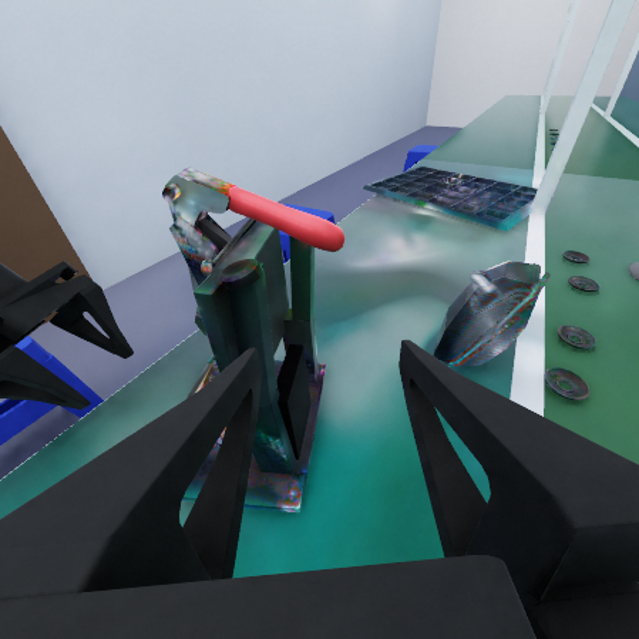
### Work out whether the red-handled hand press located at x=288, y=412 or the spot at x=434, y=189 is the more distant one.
the spot at x=434, y=189

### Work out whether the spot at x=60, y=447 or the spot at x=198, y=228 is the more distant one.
the spot at x=60, y=447

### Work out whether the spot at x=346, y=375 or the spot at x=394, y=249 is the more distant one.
the spot at x=394, y=249

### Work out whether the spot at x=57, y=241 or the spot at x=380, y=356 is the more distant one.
the spot at x=57, y=241

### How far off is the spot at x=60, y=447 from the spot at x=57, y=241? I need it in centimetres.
153.7 centimeters

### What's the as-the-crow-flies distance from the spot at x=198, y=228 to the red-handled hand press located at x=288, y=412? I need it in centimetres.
13.9 centimeters

